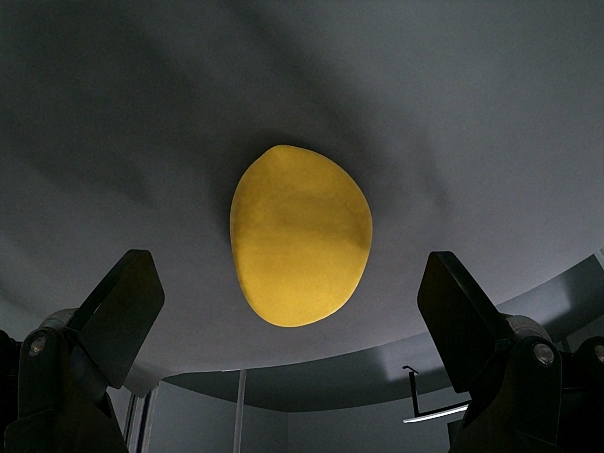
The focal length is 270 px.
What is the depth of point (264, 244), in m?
0.081
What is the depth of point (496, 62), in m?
0.066
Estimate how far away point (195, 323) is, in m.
0.215
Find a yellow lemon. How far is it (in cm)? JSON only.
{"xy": [287, 198], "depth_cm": 7.3}
